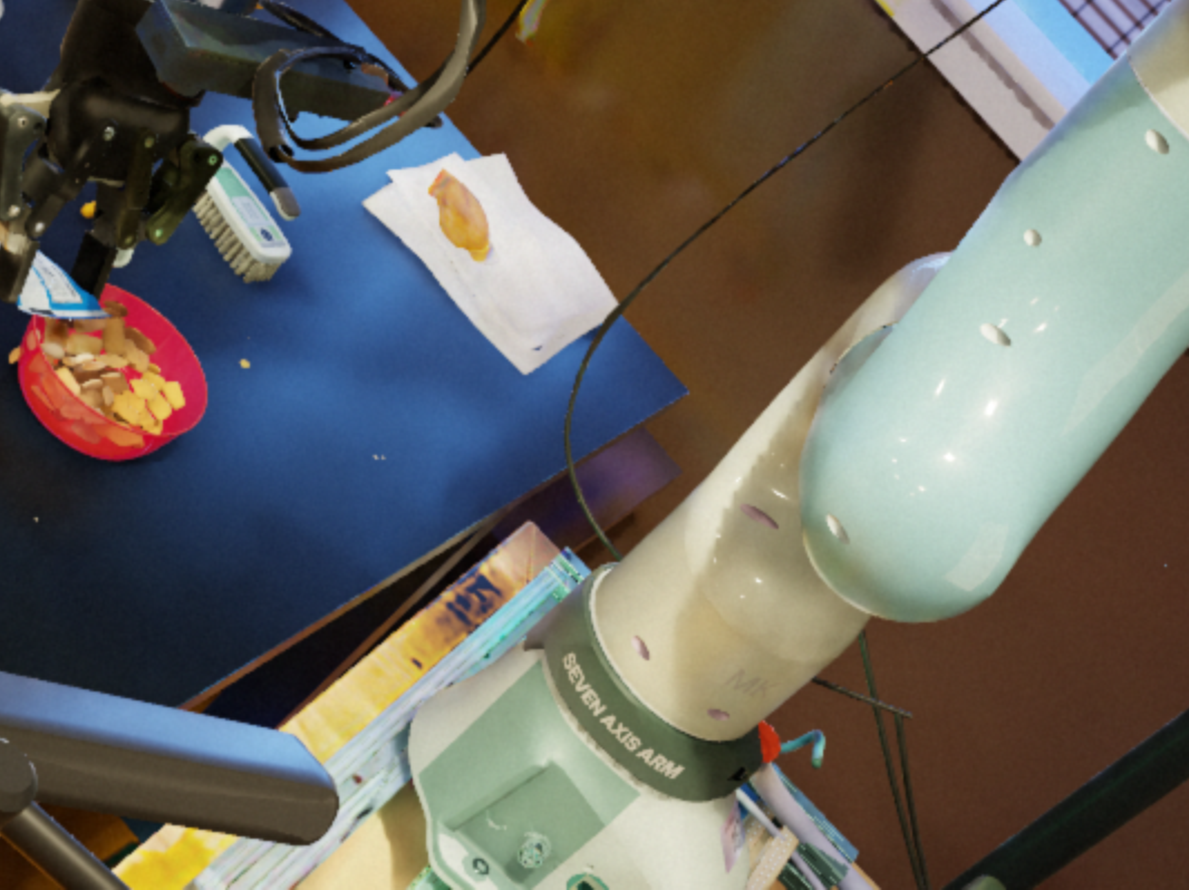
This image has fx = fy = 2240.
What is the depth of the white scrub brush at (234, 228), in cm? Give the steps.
Physical size: about 4.4 cm
Edge pixels: (214, 243), (263, 207)
Apparent size = sqrt((263 - 214)^2 + (243 - 207)^2) = 61 px
Distance = focal length * physical size / apparent size = 2240 * 4.4 / 61 = 161.6 cm
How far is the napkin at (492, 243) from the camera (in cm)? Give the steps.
Physical size: about 18.8 cm
Edge pixels: (421, 166), (577, 336)
Apparent size = sqrt((577 - 421)^2 + (336 - 166)^2) = 231 px
Distance = focal length * physical size / apparent size = 2240 * 18.8 / 231 = 182.3 cm
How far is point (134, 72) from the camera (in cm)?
108.1
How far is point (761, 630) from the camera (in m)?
1.092
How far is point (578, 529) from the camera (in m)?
2.190
